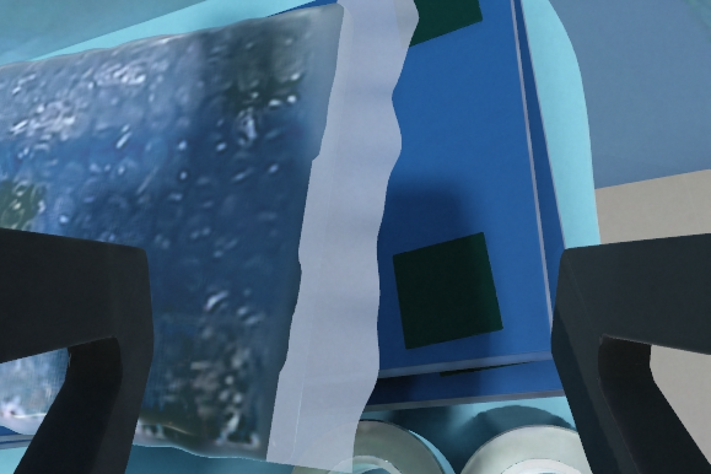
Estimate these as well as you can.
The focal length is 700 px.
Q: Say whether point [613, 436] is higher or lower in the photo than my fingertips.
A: Point [613, 436] is lower in the photo.
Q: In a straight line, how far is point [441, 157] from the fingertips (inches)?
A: The fingertips are 3.9 inches from point [441, 157].
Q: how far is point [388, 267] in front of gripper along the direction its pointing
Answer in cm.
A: 8.0 centimetres from the fingertips.
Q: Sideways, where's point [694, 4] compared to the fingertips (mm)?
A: Looks like 156 millimetres to the right.
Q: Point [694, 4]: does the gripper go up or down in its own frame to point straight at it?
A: To aim directly at point [694, 4], the end effector must shift, in its own frame, up.
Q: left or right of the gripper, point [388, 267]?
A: Right, I think.
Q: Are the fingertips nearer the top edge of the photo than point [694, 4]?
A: No.
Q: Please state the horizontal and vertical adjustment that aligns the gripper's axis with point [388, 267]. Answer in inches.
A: The gripper should go 0.5 inches to the right and 1.0 inches down.
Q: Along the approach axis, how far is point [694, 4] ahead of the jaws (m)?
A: Close to 0.232 metres.
